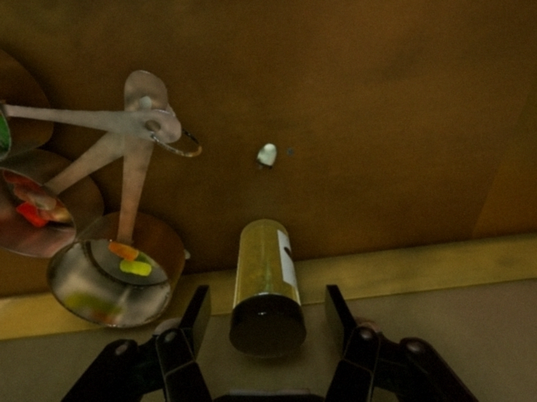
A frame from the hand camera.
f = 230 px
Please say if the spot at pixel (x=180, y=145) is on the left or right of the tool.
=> Left
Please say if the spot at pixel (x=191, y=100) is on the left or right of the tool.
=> Left
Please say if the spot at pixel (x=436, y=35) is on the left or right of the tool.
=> Right
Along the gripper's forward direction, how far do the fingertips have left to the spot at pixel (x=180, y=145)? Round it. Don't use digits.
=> Three centimetres
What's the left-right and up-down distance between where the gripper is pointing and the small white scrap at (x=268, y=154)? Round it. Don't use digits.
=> Zero centimetres to the right, nine centimetres up
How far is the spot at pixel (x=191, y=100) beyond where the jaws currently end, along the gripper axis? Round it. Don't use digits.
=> Two centimetres
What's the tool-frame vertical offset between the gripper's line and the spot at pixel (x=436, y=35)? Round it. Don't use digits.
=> Sixteen centimetres up
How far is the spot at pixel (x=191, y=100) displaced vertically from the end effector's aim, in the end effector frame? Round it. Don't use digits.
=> Twelve centimetres up
